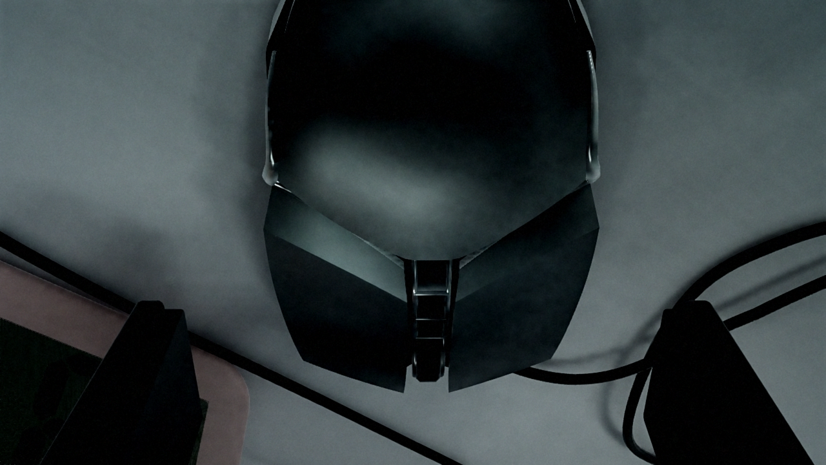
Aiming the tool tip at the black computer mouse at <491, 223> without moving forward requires 1.2 cm to the right and 1.1 cm up.
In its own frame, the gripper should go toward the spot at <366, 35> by 0.9 cm to the left and 4.4 cm up.
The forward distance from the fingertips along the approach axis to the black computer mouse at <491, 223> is 2.5 cm.
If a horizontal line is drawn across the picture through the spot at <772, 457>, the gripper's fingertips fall above it.
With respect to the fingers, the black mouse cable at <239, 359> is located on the left.
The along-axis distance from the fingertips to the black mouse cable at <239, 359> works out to 7.5 cm.
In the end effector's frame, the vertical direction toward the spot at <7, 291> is down.
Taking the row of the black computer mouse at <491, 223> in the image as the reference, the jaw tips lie below it.
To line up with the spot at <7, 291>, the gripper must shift left.
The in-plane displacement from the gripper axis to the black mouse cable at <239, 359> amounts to 4.9 cm to the left and 6.1 cm down.
